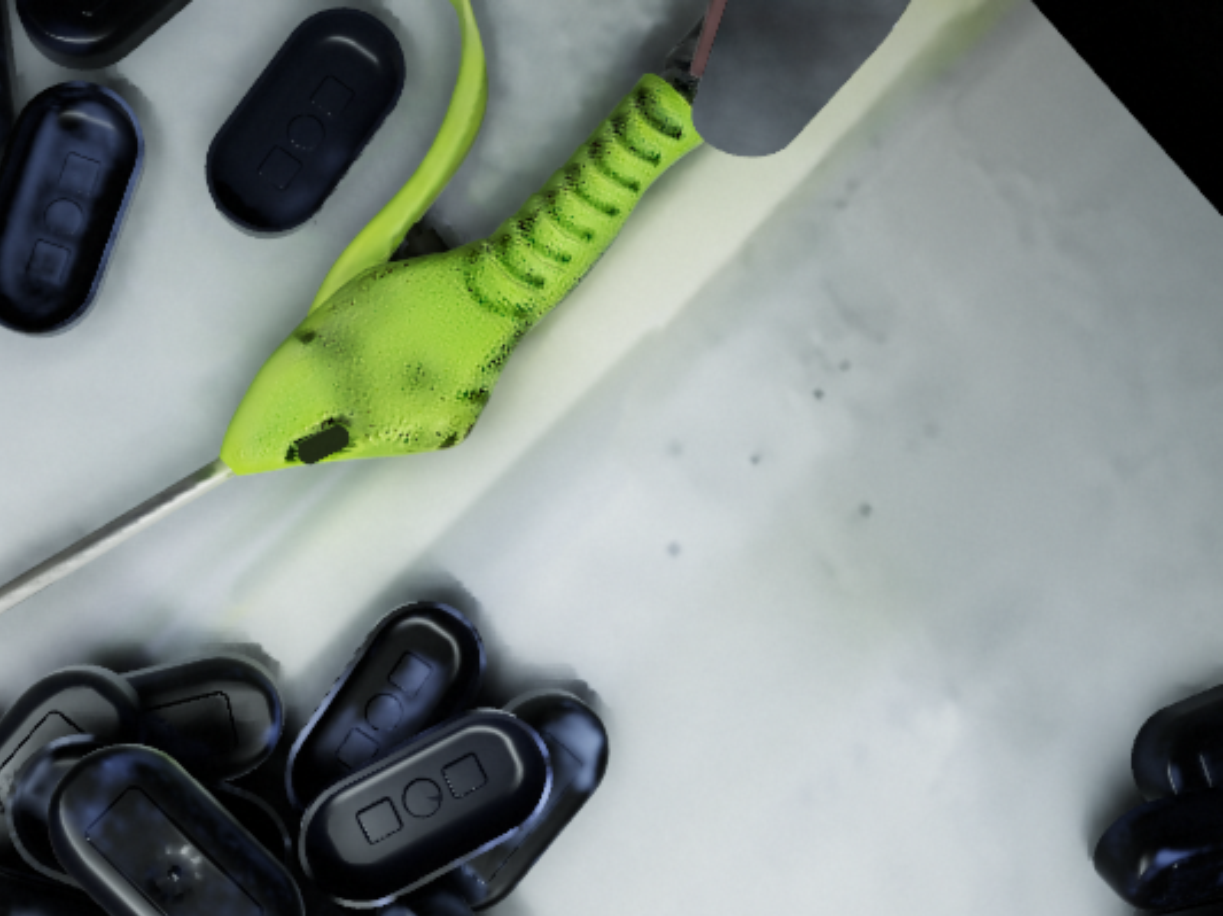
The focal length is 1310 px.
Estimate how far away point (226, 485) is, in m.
0.302
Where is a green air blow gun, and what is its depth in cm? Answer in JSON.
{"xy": [414, 343], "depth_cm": 28.6}
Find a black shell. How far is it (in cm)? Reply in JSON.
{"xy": [1185, 843], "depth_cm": 31.0}
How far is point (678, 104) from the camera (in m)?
0.300
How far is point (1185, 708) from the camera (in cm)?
33.0
